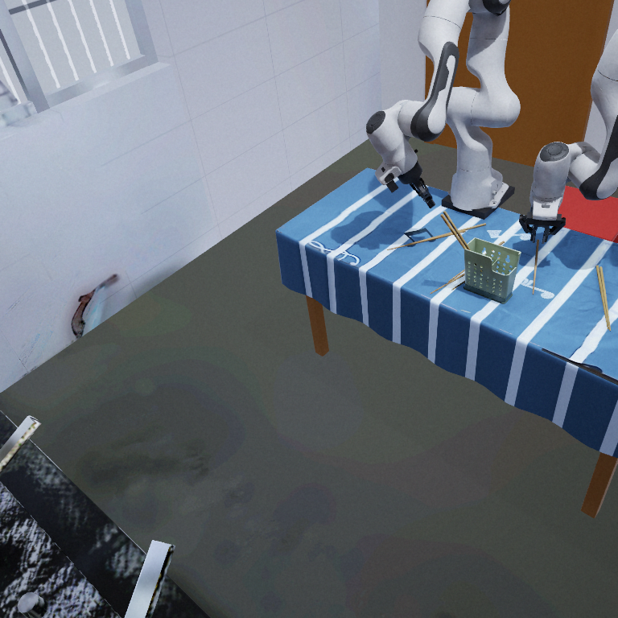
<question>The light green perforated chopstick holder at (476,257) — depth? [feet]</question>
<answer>Approx. 5.1 feet.</answer>
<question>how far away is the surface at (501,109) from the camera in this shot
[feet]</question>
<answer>Approx. 5.6 feet.</answer>
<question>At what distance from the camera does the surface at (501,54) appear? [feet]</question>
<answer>Approx. 5.5 feet.</answer>
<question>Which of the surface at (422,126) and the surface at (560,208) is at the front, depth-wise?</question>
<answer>The surface at (422,126).</answer>
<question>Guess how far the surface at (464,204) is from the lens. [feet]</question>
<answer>Approx. 6.4 feet.</answer>
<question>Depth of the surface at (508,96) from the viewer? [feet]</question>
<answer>Approx. 5.6 feet.</answer>
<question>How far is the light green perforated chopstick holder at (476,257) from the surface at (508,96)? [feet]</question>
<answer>Approx. 1.7 feet.</answer>
